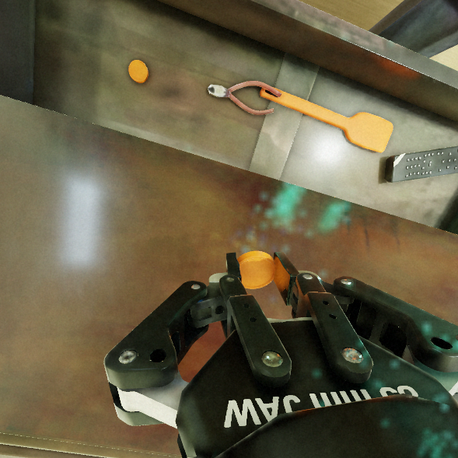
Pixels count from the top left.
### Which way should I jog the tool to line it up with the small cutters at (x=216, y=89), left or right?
left

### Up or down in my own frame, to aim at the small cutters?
up

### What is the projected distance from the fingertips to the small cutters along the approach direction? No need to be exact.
33 cm

